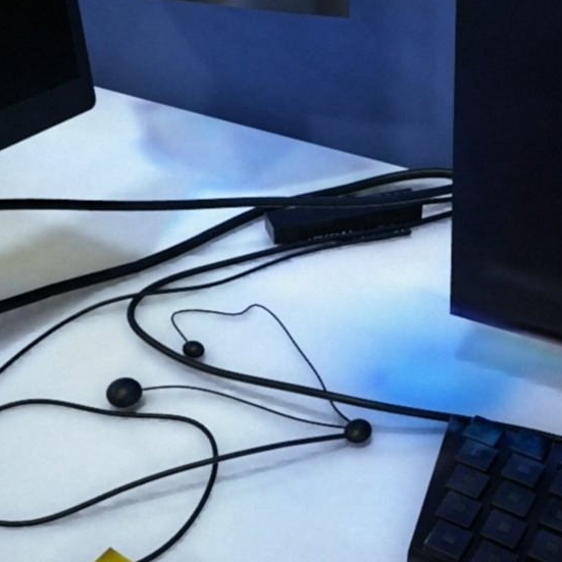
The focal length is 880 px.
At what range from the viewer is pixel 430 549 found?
310mm

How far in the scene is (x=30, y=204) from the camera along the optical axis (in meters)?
0.44

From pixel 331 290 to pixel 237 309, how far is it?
0.05m

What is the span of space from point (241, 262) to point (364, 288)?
72 millimetres

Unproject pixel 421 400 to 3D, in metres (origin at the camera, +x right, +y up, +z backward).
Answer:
(0.065, -0.055, -0.404)

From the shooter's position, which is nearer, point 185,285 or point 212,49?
point 185,285

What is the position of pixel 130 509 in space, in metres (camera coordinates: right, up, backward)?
(-0.061, -0.093, -0.356)

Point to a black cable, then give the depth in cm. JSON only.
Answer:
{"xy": [362, 402], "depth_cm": 37.7}

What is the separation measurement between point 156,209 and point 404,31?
20.2 cm

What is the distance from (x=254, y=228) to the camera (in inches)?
20.83

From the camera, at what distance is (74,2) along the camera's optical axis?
15.56 inches

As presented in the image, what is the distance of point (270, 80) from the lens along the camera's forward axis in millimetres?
630

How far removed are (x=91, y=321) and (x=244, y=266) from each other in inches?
3.60

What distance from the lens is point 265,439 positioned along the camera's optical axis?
386mm

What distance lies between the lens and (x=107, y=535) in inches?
13.58

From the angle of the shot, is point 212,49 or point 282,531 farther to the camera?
point 212,49

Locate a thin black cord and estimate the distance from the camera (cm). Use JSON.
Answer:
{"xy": [363, 427], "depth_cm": 37.9}

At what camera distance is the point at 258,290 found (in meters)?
0.48

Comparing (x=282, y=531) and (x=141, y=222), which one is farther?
(x=141, y=222)
